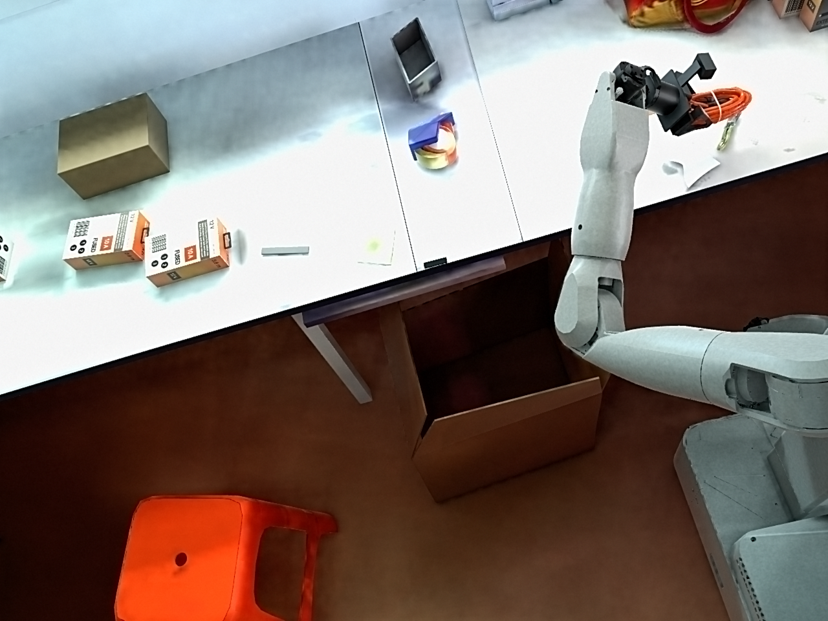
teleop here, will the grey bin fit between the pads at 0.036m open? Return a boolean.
false

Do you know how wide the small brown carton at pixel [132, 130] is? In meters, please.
0.27

